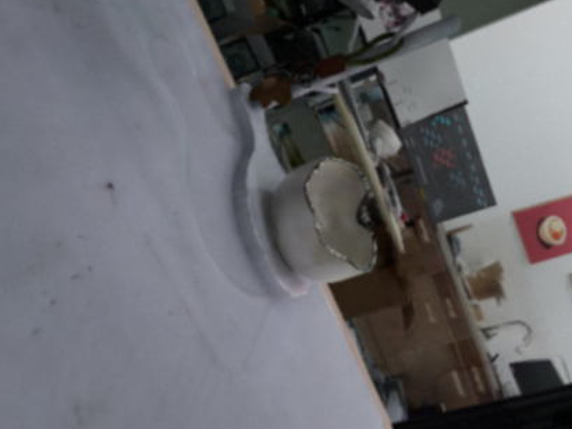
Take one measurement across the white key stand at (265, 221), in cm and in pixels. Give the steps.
Physical size ≈ 23.8 cm
Edges: (233, 87), (284, 299)
Apparent size = √((284 − 233)² + (299 − 87)²) = 218 px
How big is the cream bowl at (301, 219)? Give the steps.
Physical size ≈ 12.1 cm
Edges: (314, 160), (329, 282)
Apparent size = √((329 − 314)² + (282 − 160)²) = 123 px
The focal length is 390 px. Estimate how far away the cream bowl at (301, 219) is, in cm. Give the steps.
Depth = focal length × physical size / apparent size = 390 × 12.1 / 123 = 38.4 cm
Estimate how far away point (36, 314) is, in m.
0.164
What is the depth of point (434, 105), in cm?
179.8
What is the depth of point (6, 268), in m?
0.159
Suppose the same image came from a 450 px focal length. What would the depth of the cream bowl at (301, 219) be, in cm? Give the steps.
Depth = focal length × physical size / apparent size = 450 × 12.1 / 123 = 44.3 cm
